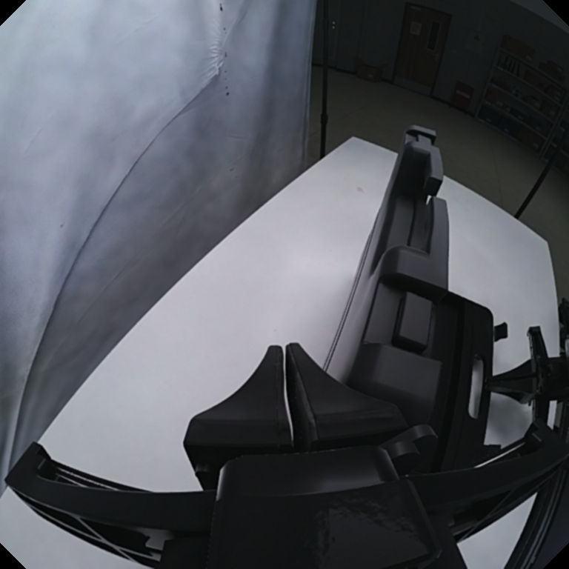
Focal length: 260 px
### Where does the spot at pixel (224, 351) sit laterally compared with the fingertips in inches?
2.7 inches to the left

### How far apart are the jaw tips and the spot at pixel (366, 224) in inches?
Around 16.2 inches

### Would the spot at pixel (525, 408) remain out ahead of the end effector after it moves 6 inches forward?
Nope

